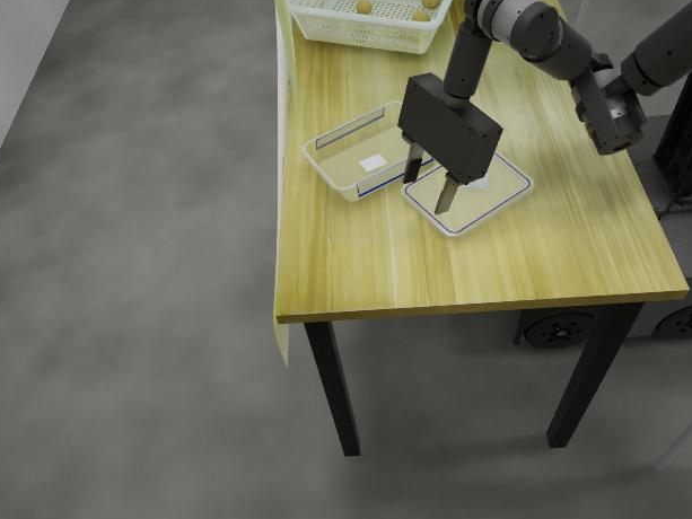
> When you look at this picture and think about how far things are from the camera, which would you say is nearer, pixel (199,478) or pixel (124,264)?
pixel (199,478)
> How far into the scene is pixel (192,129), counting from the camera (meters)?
around 2.35 m
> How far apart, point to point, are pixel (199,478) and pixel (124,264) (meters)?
around 0.79 m
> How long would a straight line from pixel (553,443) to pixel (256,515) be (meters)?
around 0.74 m
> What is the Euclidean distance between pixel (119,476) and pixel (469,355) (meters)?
around 0.98 m
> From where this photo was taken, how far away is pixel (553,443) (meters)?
around 1.45 m
